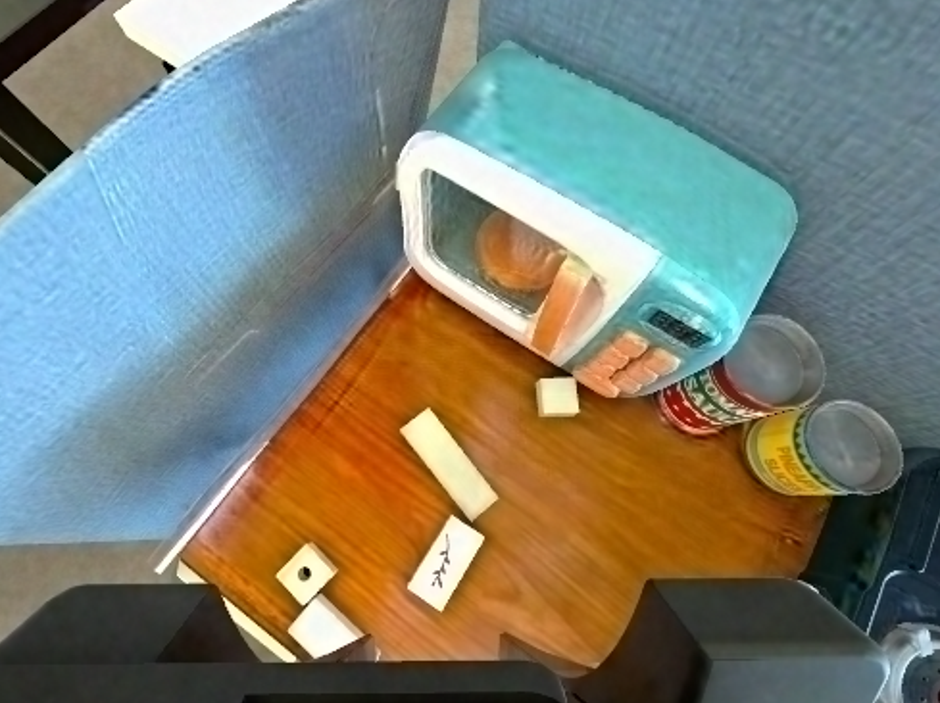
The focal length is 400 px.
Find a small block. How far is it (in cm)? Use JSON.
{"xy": [308, 557], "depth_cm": 29.4}
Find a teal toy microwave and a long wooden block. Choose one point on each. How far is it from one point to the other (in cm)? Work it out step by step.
Teal toy microwave: at (610, 189), depth ≈ 20.8 cm
Long wooden block: at (458, 469), depth ≈ 31.6 cm
Difference in the image plane ≈ 17.8 cm
Depth difference = 31.6 - 20.8 = 10.8 cm
Total distance = √(difference in the image plane² + depth difference²) = √(17.8² + 10.8²) = 20.8 cm
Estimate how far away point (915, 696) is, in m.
0.254
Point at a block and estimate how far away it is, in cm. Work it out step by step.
Position in the image: (456, 552)
Opposite edges: (423, 598), (468, 526)
Size in pixels = √((468 - 423)² + (598 - 526)²) = 85 px
Actual size ≈ 6.0 cm
Depth = focal length × actual size / size in pixels = 400 × 6.0 / 85 = 28.2 cm
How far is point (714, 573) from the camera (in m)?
0.310
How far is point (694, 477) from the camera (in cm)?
32.7
